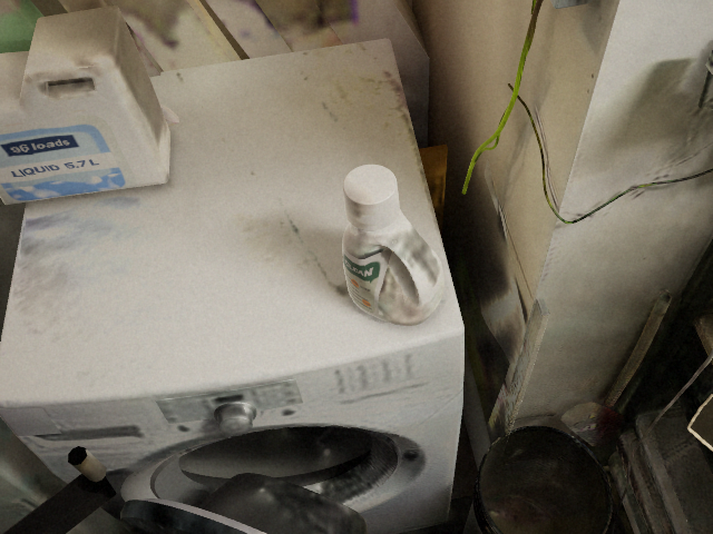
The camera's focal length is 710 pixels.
<question>closer to camera: the large white jug near (101, 109) or the spot at (386, 171)?</question>
<answer>The spot at (386, 171) is closer.</answer>
<question>Say whether the small detergent bottle near (406, 269) sits closer to the lens than the spot at (224, 94) does. Yes or no?</question>
<answer>Yes.</answer>
<question>the depth at the spot at (701, 260)?</question>
<answer>Its depth is about 102.4 centimetres.</answer>
<question>What depth does the camera see the spot at (164, 258) at?</question>
<answer>Maybe 112.5 centimetres.</answer>
